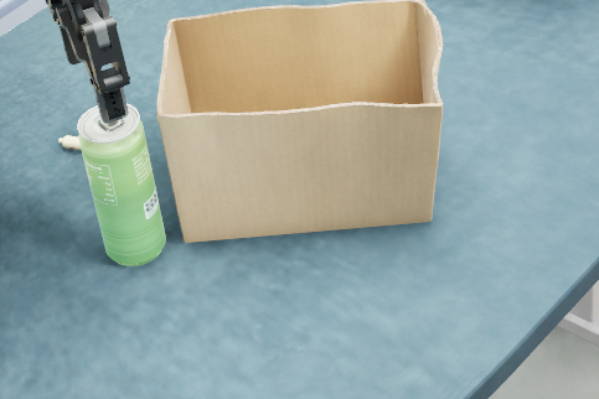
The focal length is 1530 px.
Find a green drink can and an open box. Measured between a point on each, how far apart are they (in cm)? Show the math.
Green drink can: at (120, 227), depth ≈ 132.4 cm
Open box: at (268, 103), depth ≈ 142.8 cm
Gap across the image ≈ 16.8 cm
Depth gap = 142.8 − 132.4 = 10.4 cm
Total distance = √(gap across the image² + depth gap²) = √(16.8² + 10.4²) = 19.8 cm
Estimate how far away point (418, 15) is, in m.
1.360
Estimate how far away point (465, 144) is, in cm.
143.5
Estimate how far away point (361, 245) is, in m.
1.346
